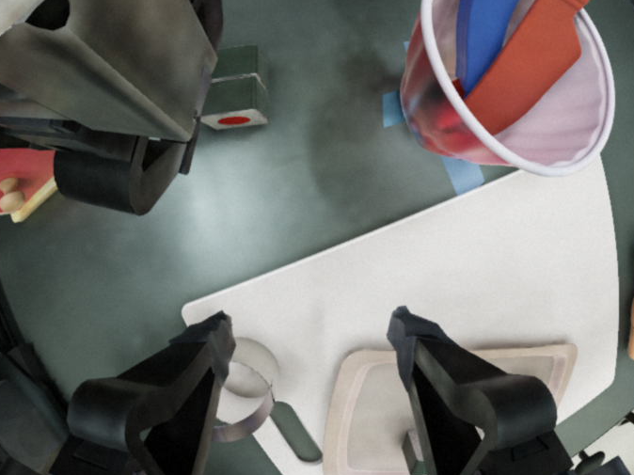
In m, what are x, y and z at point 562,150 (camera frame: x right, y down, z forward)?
(0.111, -0.039, 0.108)

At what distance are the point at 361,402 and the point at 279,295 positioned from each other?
10.4 centimetres

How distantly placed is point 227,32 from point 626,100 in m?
0.368

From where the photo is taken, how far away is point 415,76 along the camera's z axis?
12.0 centimetres

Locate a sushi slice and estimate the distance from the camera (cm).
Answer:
(250, 96), 15.6 cm

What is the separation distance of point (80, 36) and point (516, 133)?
0.647 ft

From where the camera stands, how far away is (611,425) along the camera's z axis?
236mm

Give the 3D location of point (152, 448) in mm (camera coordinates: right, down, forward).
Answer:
(-55, 71, 78)

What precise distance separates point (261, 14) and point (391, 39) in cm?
9.4

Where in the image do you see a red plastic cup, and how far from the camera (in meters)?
[551,128], 0.126 meters

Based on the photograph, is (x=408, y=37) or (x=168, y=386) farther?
(x=408, y=37)

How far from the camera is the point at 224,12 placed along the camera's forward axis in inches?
7.18

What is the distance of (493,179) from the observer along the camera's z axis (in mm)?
197

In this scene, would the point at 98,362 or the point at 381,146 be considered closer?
the point at 381,146

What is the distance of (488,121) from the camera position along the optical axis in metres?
0.156

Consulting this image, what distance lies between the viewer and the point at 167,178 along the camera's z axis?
62 mm

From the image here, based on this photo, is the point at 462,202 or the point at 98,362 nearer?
the point at 462,202

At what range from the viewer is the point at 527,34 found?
0.095 metres

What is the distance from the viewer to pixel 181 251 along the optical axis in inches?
8.26
